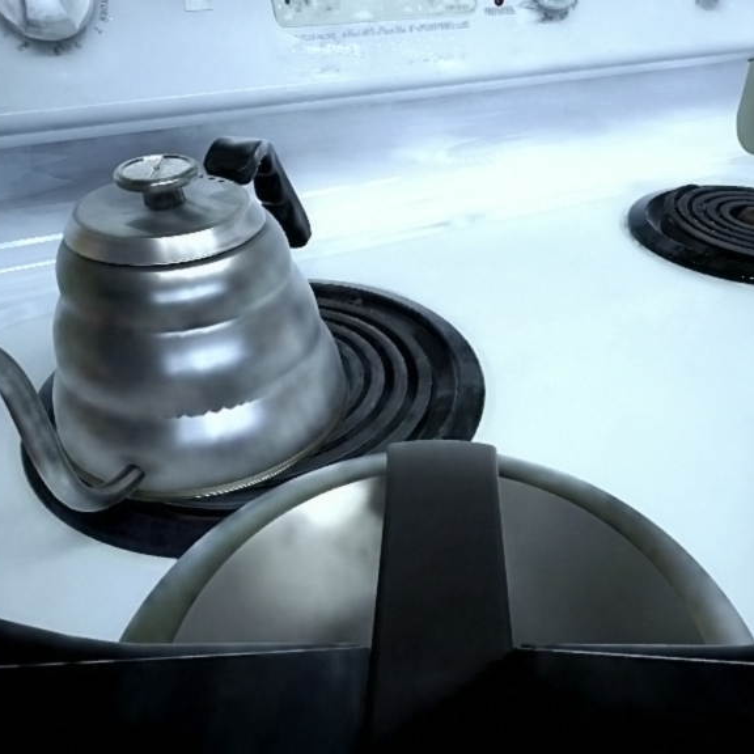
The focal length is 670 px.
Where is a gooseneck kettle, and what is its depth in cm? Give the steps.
Position in the image: (271, 373)
Edges: (27, 452), (302, 272)
Size in pixels = sqrt((302 - 27)^2 + (452 - 272)^2) = 329 px
Actual size: about 13.5 cm
Depth = focal length * actual size / size in pixels = 670 * 13.5 / 329 = 27.5 cm
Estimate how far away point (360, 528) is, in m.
0.120
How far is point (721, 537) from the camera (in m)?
0.297
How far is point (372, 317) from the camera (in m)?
0.421
